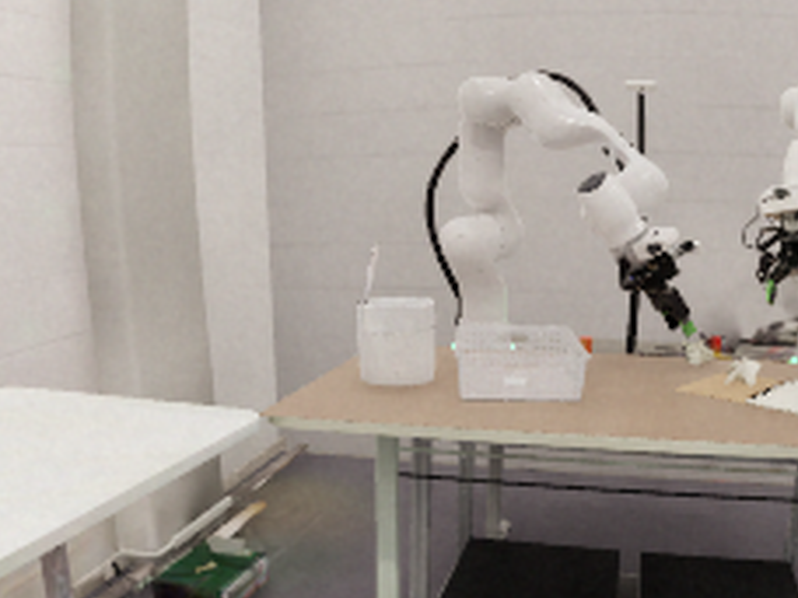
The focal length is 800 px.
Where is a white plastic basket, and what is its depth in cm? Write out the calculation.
Pixel: (481, 386)
Endpoints: (459, 363), (587, 363)
Apparent size = 587 - 459 = 128 px
True size: about 20.0 cm
Depth = focal length * true size / apparent size = 800 * 20.0 / 128 = 125.0 cm
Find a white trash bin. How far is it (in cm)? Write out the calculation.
Pixel: (407, 340)
Endpoints: (357, 312), (433, 312)
Apparent size = 433 - 357 = 76 px
True size: about 12.9 cm
Depth = focal length * true size / apparent size = 800 * 12.9 / 76 = 135.8 cm
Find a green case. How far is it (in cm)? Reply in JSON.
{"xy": [215, 596], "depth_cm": 233.8}
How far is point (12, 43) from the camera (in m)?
2.052
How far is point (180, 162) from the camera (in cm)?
268.2
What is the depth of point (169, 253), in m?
2.660
